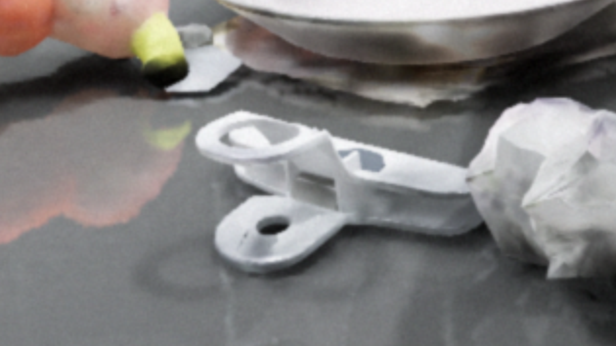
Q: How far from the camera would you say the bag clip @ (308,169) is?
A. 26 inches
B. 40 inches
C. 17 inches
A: C
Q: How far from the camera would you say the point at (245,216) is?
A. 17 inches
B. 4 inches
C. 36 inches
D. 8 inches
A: A
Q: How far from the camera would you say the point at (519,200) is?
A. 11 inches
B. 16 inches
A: B
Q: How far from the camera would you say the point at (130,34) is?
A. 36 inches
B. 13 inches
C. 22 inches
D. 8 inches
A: C
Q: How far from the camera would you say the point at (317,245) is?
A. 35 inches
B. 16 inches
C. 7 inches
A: B
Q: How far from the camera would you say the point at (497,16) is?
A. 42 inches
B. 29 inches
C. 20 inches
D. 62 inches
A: C
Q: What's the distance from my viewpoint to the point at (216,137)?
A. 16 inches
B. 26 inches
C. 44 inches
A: A
